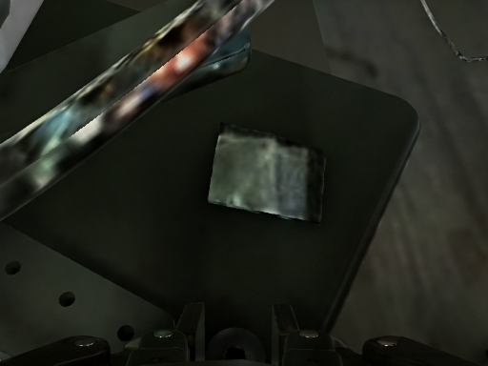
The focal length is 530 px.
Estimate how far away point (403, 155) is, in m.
0.23
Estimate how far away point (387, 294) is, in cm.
115.4
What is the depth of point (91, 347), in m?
0.12
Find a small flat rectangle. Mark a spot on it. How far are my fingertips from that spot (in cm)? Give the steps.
Where the fingertips would meet: pixel (238, 332), depth: about 17.7 cm
Small flat rectangle: pixel (274, 167), depth: about 22.3 cm
Ahead = object depth - fingertip depth = 22.3 - 17.7 = 4.6 cm
Right of the fingertips: about 1.5 cm
Down from the fingertips: about -5.7 cm
Straight-line distance = sqrt(ahead^2 + right^2 + down^2) = sqrt(4.6^2 + 1.5^2 + (-5.7)^2) = 7.5 cm
